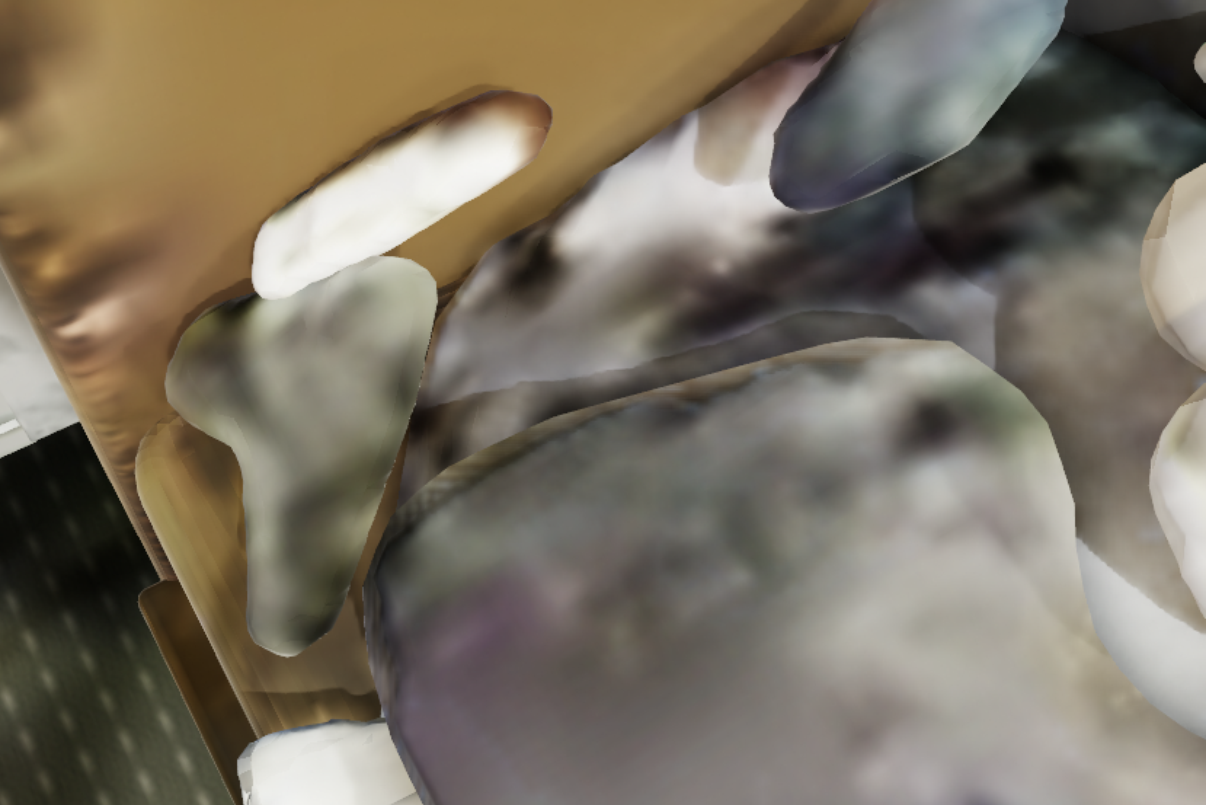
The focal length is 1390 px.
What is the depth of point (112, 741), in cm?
82.4
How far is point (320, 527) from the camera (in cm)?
33.4
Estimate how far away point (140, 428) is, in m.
0.43
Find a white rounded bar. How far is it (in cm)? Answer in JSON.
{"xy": [319, 232], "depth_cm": 33.2}
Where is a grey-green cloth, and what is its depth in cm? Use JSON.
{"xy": [290, 418], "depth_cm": 33.7}
